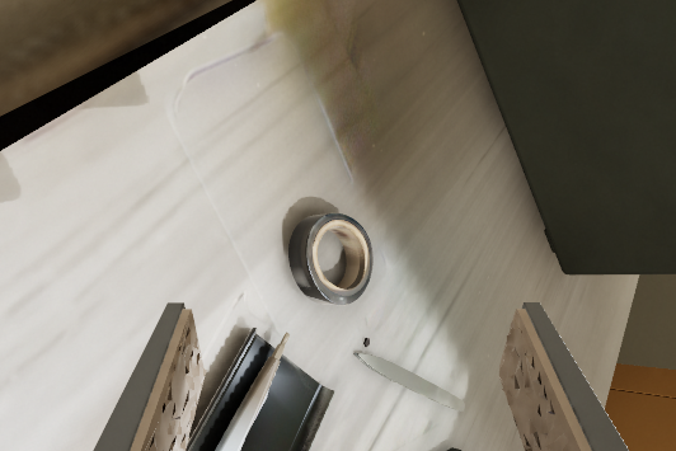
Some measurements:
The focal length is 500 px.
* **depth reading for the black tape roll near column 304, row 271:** 25.9 cm
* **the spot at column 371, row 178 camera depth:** 32.1 cm
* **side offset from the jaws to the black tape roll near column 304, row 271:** left 2.0 cm
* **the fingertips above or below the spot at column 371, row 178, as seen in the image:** below
